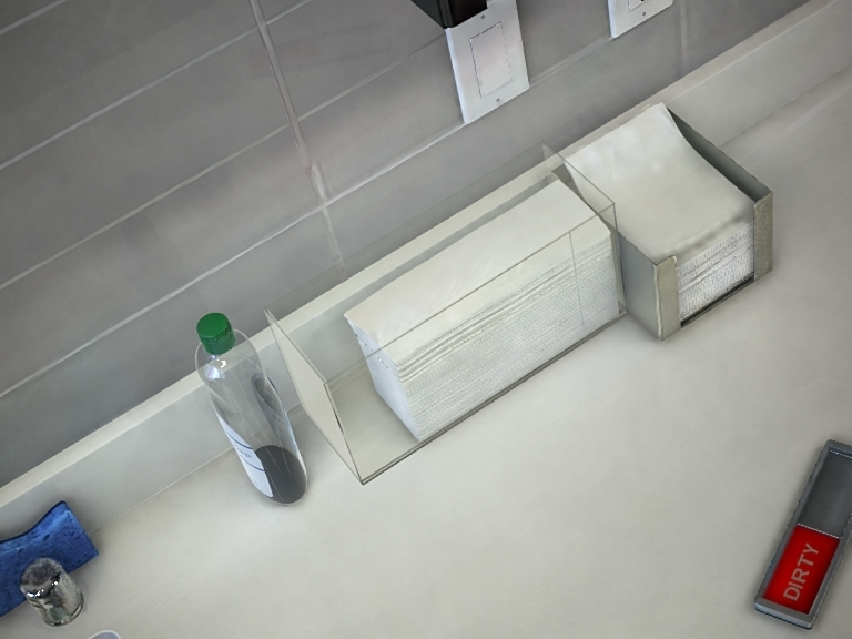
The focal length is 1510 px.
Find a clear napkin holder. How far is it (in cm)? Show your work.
Position in the image: (510, 343)
Opposite edges: (300, 404), (615, 215)
Size in pixels = sqrt((615 - 300)^2 + (404 - 215)^2) = 367 px
Actual size: about 33.3 cm
Depth = focal length * actual size / size in pixels = 1510 * 33.3 / 367 = 137.0 cm
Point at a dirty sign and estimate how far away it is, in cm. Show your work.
Position in the image: (812, 570)
Opposite edges: (789, 522), (847, 546)
Size in pixels = sqrt((847 - 789)^2 + (546 - 522)^2) = 63 px
Actual size: about 5.1 cm
Depth = focal length * actual size / size in pixels = 1510 * 5.1 / 63 = 122.2 cm
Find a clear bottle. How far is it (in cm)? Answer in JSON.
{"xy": [257, 424], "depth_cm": 128.8}
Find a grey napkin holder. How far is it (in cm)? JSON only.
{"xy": [639, 279], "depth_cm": 139.8}
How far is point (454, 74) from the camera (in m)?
1.33
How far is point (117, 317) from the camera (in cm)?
128.2
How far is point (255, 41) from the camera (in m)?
1.19
